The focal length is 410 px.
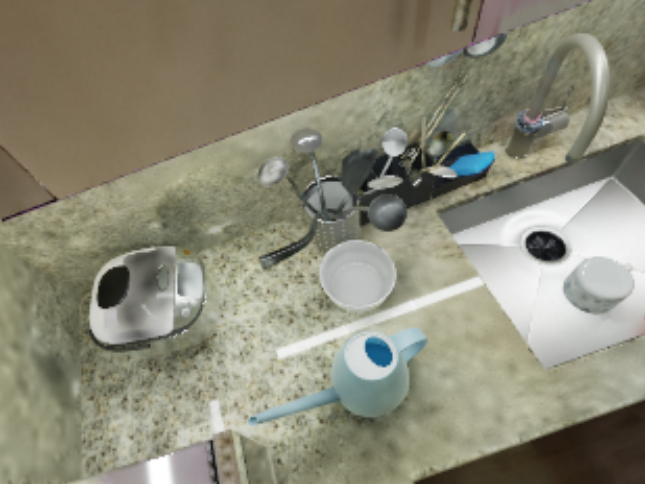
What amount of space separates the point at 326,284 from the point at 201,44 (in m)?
0.66

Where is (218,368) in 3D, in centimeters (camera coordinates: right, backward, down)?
(-22.7, -84.8, 26.7)

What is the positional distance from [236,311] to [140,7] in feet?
2.39

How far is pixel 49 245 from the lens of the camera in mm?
778

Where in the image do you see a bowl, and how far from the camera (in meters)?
[347, 268], 0.939 meters

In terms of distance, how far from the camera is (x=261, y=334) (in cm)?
87.8

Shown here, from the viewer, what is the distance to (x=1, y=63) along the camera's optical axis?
9.71 inches

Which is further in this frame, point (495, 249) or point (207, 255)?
point (495, 249)

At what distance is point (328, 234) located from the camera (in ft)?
2.94

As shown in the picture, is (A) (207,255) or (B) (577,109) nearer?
(A) (207,255)

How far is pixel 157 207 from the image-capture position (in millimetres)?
814

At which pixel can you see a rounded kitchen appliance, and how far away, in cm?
(147, 313), 71.0 cm

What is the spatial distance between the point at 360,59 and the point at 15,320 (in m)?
0.77

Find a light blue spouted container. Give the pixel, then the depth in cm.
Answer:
(366, 382), 65.9 cm

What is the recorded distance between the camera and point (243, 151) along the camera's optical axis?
781 millimetres

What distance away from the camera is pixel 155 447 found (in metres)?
0.78

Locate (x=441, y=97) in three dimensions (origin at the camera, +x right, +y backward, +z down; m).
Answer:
(0.236, -0.877, -0.302)

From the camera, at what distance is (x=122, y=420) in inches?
31.69

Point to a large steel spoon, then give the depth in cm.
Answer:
(301,144), 75.9 cm

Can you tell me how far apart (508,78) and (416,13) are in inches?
25.64
